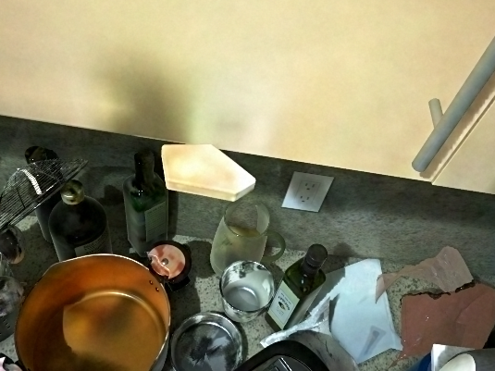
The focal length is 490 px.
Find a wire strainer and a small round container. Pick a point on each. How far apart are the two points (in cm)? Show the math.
Wire strainer: pixel (64, 183), depth: about 63.0 cm
Small round container: pixel (247, 284), depth: about 96.2 cm
Difference in the image plane: about 29.8 cm
Depth difference = 96.2 - 63.0 = 33.2 cm
Total distance = sqrt(difference in the image plane^2 + depth difference^2) = sqrt(29.8^2 + 33.2^2) = 44.6 cm
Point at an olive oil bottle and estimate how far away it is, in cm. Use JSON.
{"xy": [302, 275], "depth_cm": 77.1}
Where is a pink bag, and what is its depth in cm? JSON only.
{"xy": [440, 316], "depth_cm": 90.2}
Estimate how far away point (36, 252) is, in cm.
93.4
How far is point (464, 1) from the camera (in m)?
0.291
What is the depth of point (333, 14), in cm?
30.1
